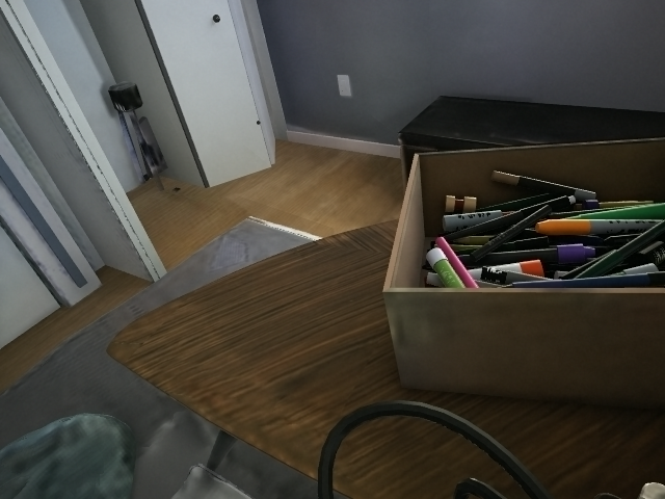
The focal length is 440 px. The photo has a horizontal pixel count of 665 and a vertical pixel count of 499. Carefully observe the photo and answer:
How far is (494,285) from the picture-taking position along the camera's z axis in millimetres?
348

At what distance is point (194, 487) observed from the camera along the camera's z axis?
718 mm

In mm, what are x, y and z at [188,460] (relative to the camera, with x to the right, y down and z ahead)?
(-284, 416, 877)

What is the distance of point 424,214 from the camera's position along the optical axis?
0.466 meters

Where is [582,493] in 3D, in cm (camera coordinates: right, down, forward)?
(15.1, 14.7, 26.8)

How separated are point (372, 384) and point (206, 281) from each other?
106.2cm

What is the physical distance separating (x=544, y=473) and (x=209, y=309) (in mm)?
322

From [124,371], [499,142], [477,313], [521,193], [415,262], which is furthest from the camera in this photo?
[499,142]

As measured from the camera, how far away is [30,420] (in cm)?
102.7

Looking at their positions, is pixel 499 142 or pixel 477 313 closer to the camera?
pixel 477 313

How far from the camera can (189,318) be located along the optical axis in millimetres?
446

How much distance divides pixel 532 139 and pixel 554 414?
1811 mm

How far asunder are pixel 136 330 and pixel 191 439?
0.570 metres

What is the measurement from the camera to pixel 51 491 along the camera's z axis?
0.806 metres

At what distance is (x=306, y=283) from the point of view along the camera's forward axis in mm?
461

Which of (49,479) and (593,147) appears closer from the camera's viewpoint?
(593,147)

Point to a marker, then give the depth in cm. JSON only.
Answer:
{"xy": [590, 224], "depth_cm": 36.2}

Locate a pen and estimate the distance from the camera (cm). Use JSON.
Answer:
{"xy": [524, 213], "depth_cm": 40.3}

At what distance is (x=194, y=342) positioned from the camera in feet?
1.372
